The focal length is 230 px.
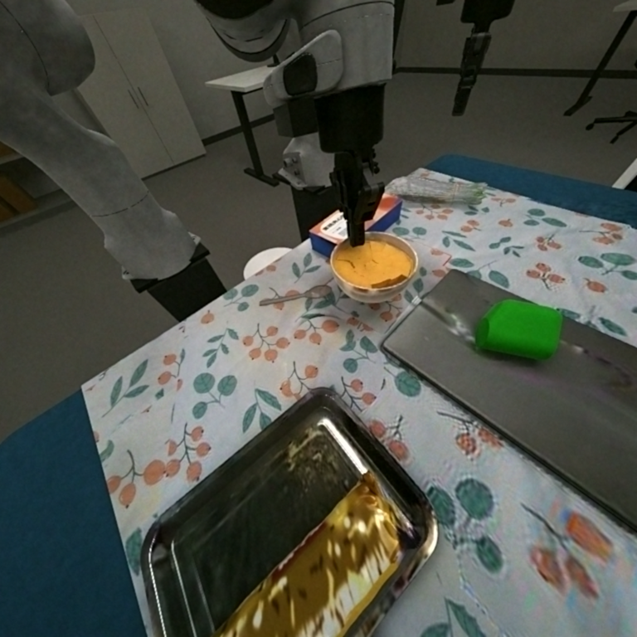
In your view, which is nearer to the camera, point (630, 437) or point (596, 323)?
point (630, 437)

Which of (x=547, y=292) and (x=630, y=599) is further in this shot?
(x=547, y=292)

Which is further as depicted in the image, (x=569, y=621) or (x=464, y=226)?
(x=464, y=226)

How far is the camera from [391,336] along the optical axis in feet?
1.127

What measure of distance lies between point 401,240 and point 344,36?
213mm

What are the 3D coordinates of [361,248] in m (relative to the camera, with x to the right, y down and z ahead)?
(0.066, -0.108, 0.353)

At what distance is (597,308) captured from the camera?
1.136 ft

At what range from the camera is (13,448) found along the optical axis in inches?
12.60

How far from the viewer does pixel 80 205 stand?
38.5 cm

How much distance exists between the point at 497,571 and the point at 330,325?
0.312 m

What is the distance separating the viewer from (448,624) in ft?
0.629

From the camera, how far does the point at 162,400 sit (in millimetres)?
337

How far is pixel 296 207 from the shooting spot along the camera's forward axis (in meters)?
0.782

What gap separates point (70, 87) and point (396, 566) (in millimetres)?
698

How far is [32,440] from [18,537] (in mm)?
119

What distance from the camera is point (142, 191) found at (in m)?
0.417

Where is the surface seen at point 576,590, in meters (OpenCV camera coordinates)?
(0.219, 0.231, 0.195)
